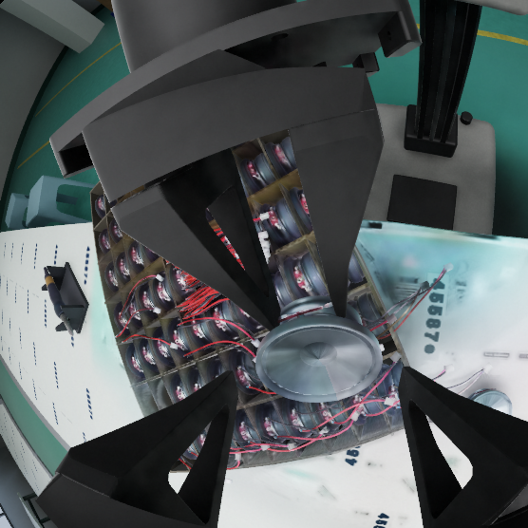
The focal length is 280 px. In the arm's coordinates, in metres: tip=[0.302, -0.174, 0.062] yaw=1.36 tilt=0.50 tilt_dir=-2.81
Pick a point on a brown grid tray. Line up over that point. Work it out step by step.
Brown grid tray: at (153, 390)
Going straight down, the gripper lands at: (327, 371)
Error right in the image ≈ -0.238 m
Error up in the image ≈ -0.084 m
Image right, in the arm's axes = (cos(yaw), sin(yaw)) = (cos(1.36), sin(1.36)) = (0.209, 0.978)
Image up, in the arm's axes = (-sin(yaw), cos(yaw)) = (-0.978, 0.209)
Move = error right × image right + error up × image up = -0.238 × (0.209, 0.978) + (-0.084) × (-0.978, 0.209) = (0.032, -0.250) m
Target = tip + move = (0.302, -0.174) + (0.032, -0.250) = (0.334, -0.424) m
Distance to move = √(0.032² + (-0.250)²) = 0.252 m
Lined up already (within 0.02 m)? 0.252 ≥ 0.02, so no
